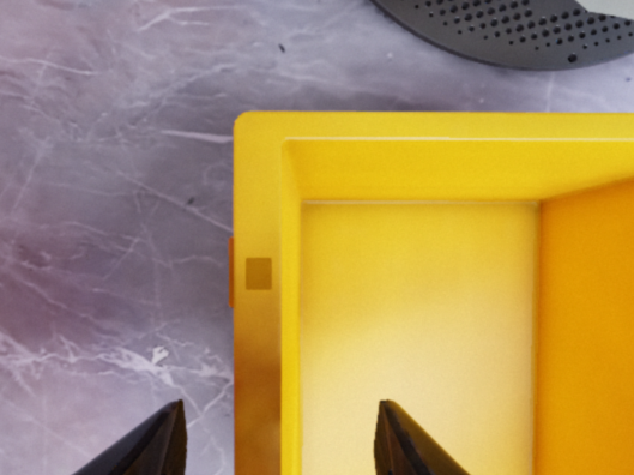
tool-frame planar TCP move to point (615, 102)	Right: 0.131 m and up: 0.074 m.
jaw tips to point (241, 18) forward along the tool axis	0.108 m.
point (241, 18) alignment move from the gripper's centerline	Left: 0.020 m and up: 0.105 m.
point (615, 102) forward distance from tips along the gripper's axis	0.098 m.
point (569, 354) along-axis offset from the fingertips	0.044 m.
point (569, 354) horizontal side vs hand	Right.
